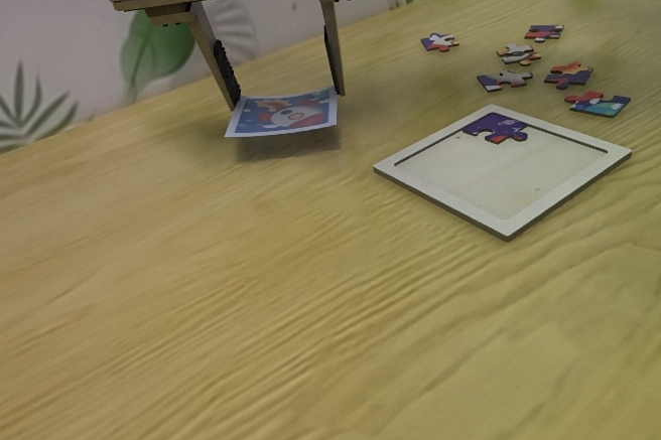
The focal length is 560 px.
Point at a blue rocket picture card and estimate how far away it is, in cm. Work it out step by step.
Pixel: (322, 105)
Edge pixels: (230, 118), (336, 106)
Span in pixels = √((336 − 230)² + (118 − 106)²) = 107 px
Physical span ≈ 7.5 cm
Depth = focal length × physical span ÷ span in pixels = 560 × 7.5 ÷ 107 = 39.3 cm
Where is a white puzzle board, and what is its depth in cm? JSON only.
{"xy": [524, 185], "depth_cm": 31.8}
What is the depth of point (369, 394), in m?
0.221
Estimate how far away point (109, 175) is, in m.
0.399
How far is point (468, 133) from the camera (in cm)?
37.4
